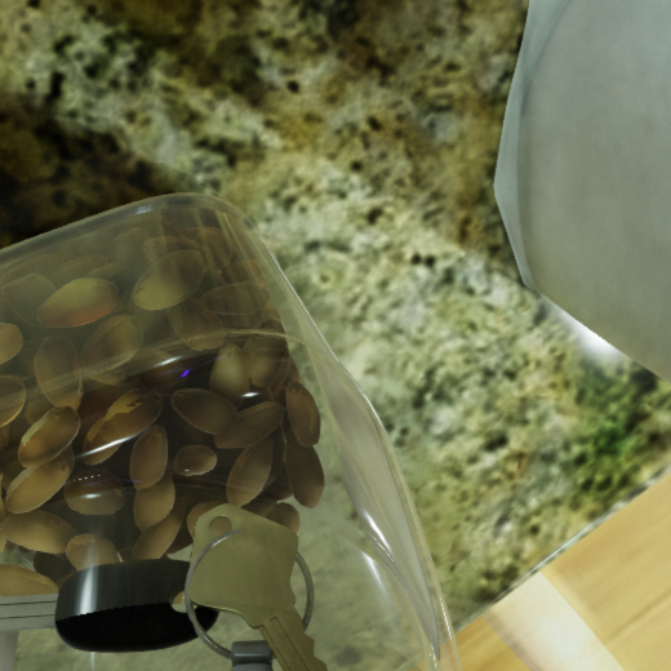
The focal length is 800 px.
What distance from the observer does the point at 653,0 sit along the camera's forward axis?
201 mm

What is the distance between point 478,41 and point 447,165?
4.1 cm

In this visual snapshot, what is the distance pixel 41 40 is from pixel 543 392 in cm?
21.8

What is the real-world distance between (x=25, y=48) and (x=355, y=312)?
13.7 centimetres

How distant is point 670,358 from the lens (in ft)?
0.72

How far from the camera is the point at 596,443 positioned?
0.33m

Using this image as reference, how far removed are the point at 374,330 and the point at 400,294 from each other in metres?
0.02

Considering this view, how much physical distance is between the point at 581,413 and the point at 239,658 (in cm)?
20.2

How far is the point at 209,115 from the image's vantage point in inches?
9.59

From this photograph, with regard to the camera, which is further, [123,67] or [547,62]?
[547,62]

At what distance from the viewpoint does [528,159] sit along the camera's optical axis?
0.26 meters

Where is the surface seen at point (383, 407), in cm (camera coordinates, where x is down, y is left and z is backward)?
(2.6, -1.7, -30.1)

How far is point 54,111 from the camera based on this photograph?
0.759ft

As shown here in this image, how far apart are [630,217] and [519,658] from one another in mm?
359

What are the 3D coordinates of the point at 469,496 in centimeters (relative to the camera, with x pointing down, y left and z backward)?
(6.2, -5.2, -32.7)

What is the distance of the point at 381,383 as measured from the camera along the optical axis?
297 mm

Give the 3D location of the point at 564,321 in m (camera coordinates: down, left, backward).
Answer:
(-0.006, -0.085, -0.307)

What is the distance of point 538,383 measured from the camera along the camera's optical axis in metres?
0.32

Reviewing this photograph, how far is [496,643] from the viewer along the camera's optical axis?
0.49m
